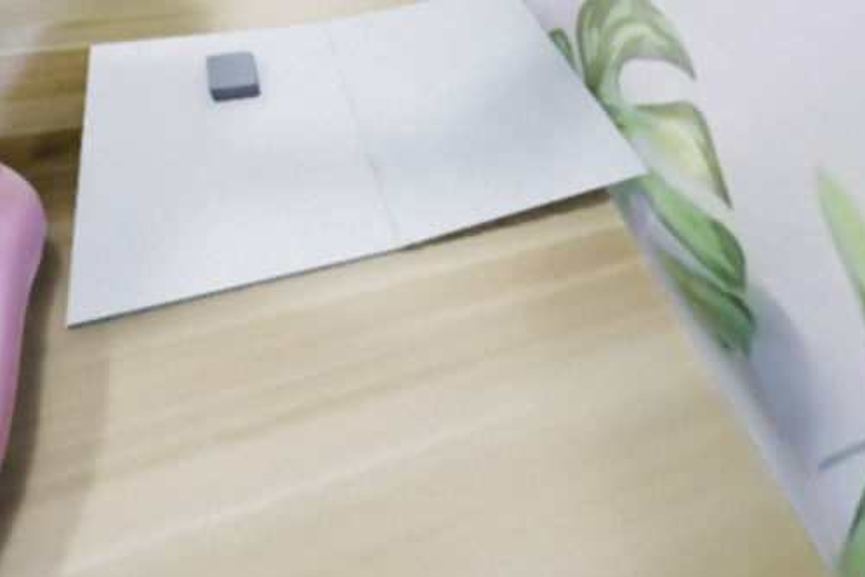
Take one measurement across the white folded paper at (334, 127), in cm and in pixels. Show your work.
Real size: about 29.8 cm
Opposite edges: (78, 188), (573, 71)
Size in pixels = sqrt((573 - 78)^2 + (188 - 71)^2) = 509 px
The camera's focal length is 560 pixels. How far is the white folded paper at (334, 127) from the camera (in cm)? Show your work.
Depth = focal length * real size / size in pixels = 560 * 29.8 / 509 = 32.8 cm
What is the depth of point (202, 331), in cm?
25.5
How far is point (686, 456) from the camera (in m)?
0.243
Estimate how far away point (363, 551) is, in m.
0.208
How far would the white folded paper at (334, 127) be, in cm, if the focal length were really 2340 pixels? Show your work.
Depth = focal length * real size / size in pixels = 2340 * 29.8 / 509 = 137.0 cm
